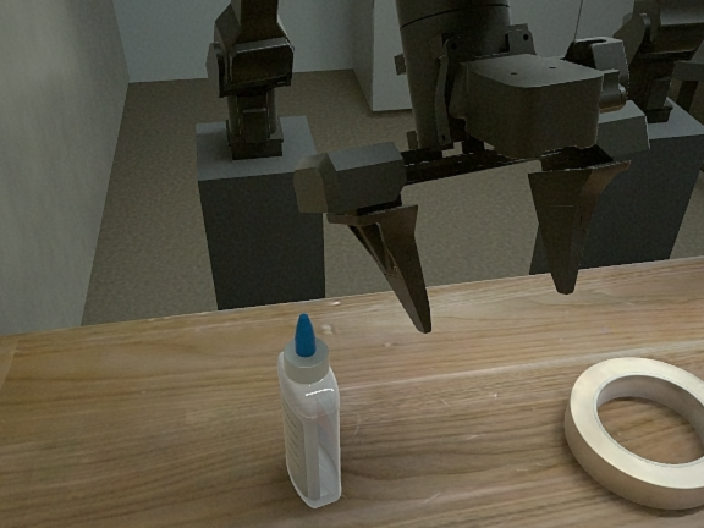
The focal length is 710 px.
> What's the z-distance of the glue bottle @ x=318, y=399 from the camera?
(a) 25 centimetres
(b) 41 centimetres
b
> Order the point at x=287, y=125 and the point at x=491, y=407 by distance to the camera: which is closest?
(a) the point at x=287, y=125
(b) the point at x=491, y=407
b
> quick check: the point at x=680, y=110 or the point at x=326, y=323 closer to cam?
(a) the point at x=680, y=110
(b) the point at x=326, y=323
b
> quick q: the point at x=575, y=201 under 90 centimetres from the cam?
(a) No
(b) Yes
b
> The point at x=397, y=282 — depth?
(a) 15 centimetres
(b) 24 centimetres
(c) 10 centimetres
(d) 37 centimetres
d
